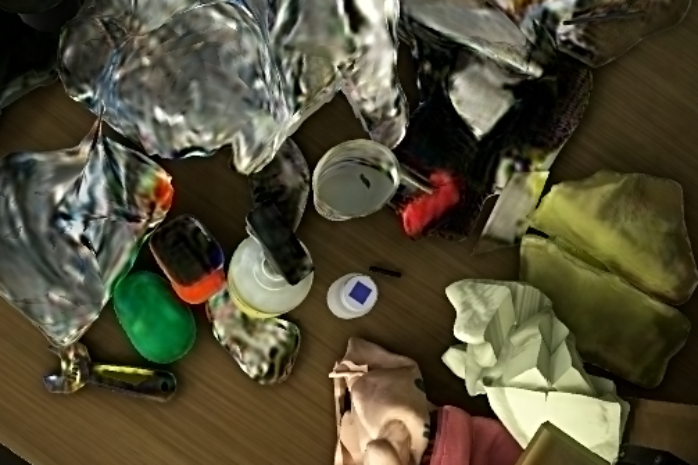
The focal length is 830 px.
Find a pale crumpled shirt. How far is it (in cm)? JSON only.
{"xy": [501, 325], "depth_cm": 69.5}
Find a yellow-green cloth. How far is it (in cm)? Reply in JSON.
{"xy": [620, 340], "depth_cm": 78.4}
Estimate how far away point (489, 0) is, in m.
0.786
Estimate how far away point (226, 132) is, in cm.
76.3
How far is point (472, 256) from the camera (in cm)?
80.6
